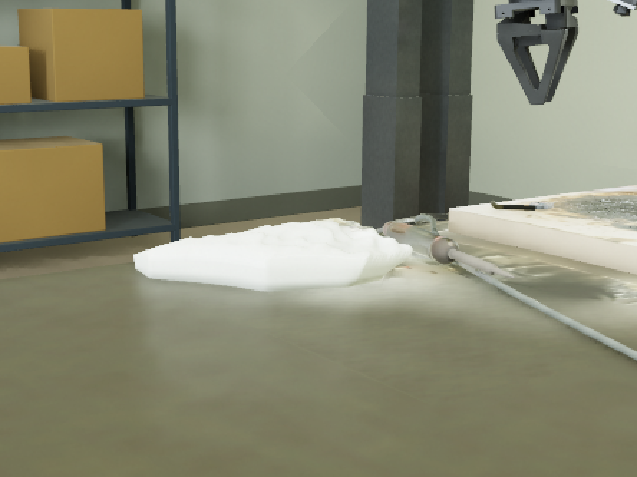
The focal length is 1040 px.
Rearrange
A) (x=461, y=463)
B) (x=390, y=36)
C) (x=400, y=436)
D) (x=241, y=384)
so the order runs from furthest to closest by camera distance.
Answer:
1. (x=390, y=36)
2. (x=241, y=384)
3. (x=400, y=436)
4. (x=461, y=463)

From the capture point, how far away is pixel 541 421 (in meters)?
0.58

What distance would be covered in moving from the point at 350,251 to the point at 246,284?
93mm

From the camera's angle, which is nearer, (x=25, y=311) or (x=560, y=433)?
(x=560, y=433)

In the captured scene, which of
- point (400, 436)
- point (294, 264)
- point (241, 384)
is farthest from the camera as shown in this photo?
point (294, 264)

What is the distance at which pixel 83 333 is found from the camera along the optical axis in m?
0.73

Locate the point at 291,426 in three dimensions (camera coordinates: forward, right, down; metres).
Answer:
(0.566, -0.014, 0.102)

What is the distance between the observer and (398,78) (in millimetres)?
1415

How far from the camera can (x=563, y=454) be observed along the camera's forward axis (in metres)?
0.53

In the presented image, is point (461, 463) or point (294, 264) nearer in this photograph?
point (461, 463)

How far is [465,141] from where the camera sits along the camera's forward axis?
1.50 meters

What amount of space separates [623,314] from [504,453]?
295mm

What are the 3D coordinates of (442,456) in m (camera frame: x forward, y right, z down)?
(0.529, 0.063, 0.111)

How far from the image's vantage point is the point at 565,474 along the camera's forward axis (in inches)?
20.02

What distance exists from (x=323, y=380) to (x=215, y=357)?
82 millimetres

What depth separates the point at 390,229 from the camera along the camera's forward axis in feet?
3.32

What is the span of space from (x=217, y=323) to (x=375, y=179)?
0.75 metres

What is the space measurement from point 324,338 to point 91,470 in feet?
0.81

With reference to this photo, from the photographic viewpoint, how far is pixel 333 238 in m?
0.88

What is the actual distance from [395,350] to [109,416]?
0.682ft

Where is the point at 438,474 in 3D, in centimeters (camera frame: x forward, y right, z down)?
(50.7, 5.8, 11.5)

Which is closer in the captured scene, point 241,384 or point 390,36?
point 241,384

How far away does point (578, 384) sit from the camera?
635 millimetres
